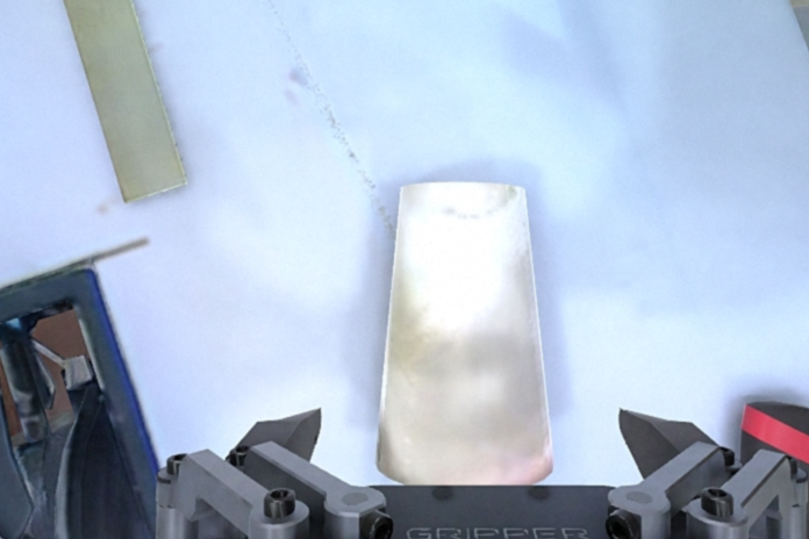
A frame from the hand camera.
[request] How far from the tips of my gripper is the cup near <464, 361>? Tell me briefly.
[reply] The gap is 1.7 centimeters.
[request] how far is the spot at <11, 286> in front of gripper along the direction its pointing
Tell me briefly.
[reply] 8.0 centimeters in the pointing direction.
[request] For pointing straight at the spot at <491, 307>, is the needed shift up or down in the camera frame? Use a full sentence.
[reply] It has to go up to point at the spot at <491, 307>.
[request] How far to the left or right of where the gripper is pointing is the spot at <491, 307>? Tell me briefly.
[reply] Around 1.0 centimeters right.
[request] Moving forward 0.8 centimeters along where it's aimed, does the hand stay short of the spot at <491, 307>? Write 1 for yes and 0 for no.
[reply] 1
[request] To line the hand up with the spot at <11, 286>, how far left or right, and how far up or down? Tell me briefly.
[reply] Just 21.9 centimeters left and 3.3 centimeters up.
